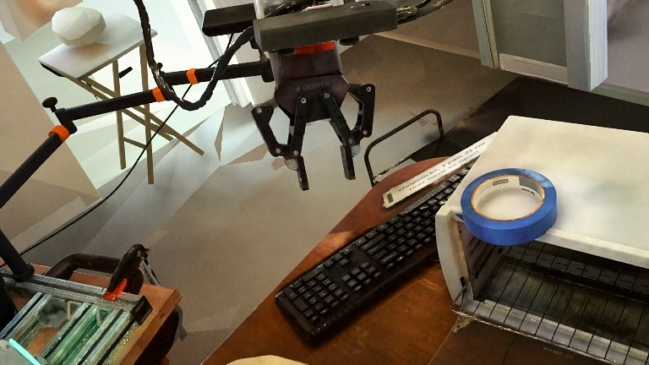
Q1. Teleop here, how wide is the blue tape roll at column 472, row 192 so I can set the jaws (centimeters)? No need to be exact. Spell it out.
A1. Eleven centimetres.

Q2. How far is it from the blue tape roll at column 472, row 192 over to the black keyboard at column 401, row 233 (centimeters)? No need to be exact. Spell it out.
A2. Thirty centimetres.

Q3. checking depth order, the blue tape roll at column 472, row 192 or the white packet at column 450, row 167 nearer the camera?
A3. The blue tape roll.

